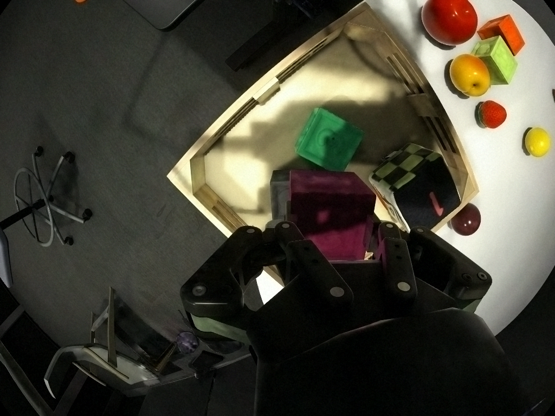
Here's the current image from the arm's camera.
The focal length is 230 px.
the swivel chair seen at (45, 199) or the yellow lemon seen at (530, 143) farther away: The swivel chair
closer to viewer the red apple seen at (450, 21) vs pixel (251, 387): The red apple seen at (450, 21)
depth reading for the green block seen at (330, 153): 9.2 inches
